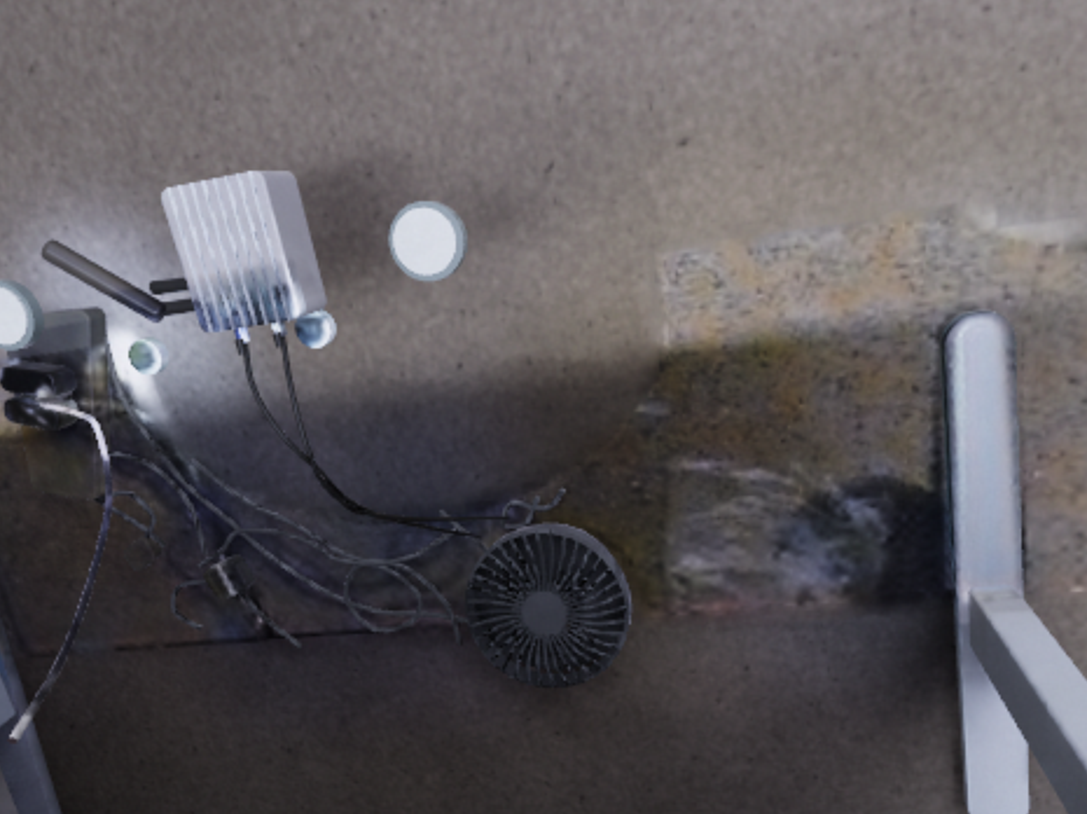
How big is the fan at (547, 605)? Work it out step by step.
Physical span: about 21.1 cm
Endpoints: (465, 605), (631, 605)
Span in pixels = 631 - 465 = 166 px
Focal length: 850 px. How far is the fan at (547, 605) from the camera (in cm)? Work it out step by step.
Depth = focal length * physical span / span in pixels = 850 * 21.1 / 166 = 108.0 cm
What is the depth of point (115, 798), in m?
1.373
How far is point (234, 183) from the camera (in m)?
0.628
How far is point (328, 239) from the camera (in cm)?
101.1
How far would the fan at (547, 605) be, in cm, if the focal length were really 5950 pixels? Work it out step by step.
Depth = focal length * physical span / span in pixels = 5950 * 21.1 / 166 = 756.3 cm
